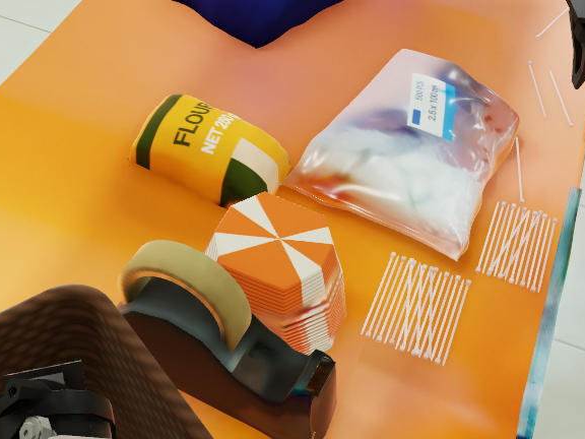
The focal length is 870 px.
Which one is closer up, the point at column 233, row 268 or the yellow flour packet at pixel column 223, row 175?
point at column 233, row 268

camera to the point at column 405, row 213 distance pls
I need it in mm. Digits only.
811

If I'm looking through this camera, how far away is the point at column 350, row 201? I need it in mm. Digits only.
827

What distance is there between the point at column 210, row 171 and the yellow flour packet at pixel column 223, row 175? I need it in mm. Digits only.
13

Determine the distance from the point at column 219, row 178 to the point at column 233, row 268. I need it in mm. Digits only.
163

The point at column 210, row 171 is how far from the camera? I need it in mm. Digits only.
806

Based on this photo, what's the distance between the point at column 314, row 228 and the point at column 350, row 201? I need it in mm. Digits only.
139

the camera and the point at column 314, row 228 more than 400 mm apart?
yep

